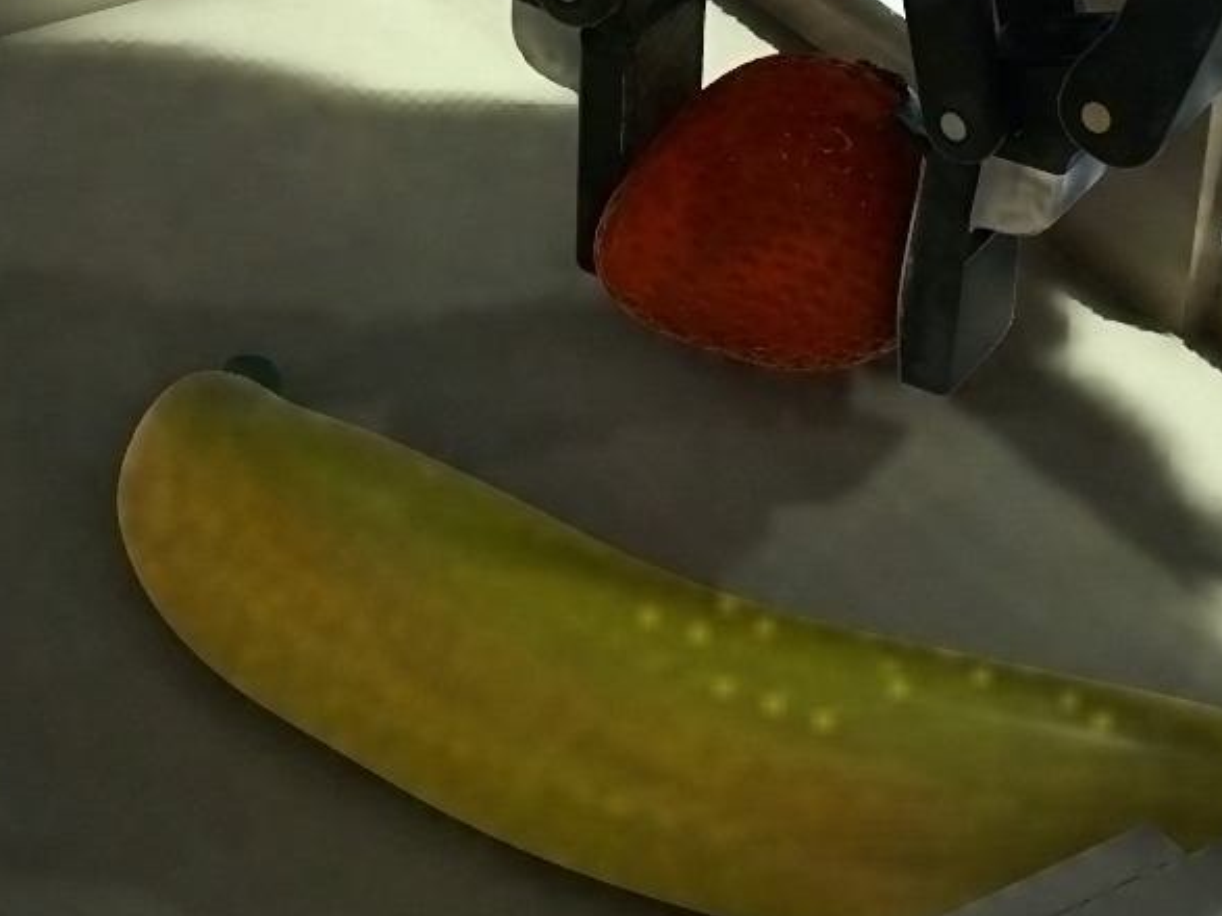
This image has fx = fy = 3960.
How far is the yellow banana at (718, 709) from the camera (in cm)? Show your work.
Actual span ≈ 3.5 cm
Opposite edges: (651, 897), (756, 604)
Span in the image = √((756 - 651)² + (897 - 604)²) = 311 px
Depth = focal length × actual span / span in the image = 3960 × 3.5 / 311 = 44.6 cm
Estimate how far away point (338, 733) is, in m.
0.450
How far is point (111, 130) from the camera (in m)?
0.583
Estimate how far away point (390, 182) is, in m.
0.576
